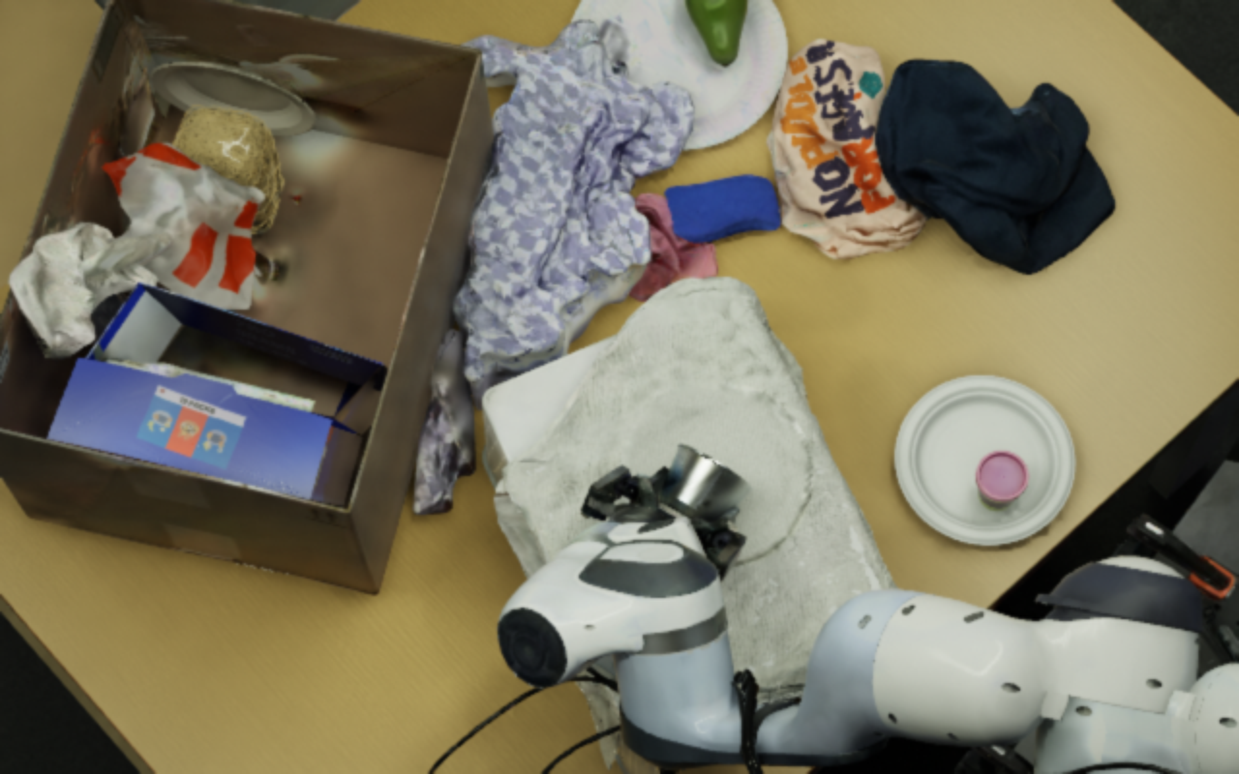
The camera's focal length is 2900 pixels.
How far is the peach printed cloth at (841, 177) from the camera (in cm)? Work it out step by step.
Actual size ≈ 22.1 cm
Opposite edges: (805, 46), (863, 255)
Apparent size = √((863 - 805)² + (255 - 46)²) = 217 px
Depth = focal length × actual size / apparent size = 2900 × 22.1 / 217 = 295.3 cm
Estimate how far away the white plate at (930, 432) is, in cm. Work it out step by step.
Actual size ≈ 17.5 cm
Opposite edges: (894, 460), (1074, 460)
Apparent size = 1074 - 894 = 180 px
Depth = focal length × actual size / apparent size = 2900 × 17.5 / 180 = 281.9 cm
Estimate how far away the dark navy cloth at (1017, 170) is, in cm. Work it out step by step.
Actual size ≈ 25.6 cm
Opposite edges: (888, 86), (1099, 224)
Apparent size = √((1099 - 888)² + (224 - 86)²) = 252 px
Depth = focal length × actual size / apparent size = 2900 × 25.6 / 252 = 294.6 cm
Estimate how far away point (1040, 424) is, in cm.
283.9
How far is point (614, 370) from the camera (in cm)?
269.2
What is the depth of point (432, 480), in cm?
281.6
